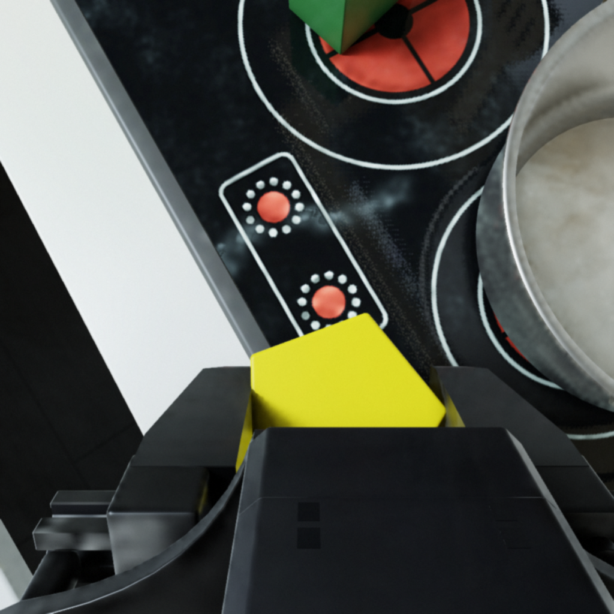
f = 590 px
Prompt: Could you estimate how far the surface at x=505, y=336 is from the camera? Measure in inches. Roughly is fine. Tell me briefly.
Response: 8in from the camera.

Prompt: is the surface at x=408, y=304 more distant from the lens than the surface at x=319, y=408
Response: yes

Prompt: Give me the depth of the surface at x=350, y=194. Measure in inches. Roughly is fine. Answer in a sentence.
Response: It's 8in away.

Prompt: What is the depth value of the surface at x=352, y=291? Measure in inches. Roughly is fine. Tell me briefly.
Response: 8in, roughly.

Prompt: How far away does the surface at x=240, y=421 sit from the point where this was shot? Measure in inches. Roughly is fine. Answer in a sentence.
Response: That's 4in.

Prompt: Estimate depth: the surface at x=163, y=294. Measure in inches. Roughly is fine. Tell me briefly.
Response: Roughly 8in from the viewpoint.

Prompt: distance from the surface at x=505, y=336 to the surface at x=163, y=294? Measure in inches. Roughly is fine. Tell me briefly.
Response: Looks like 4in.

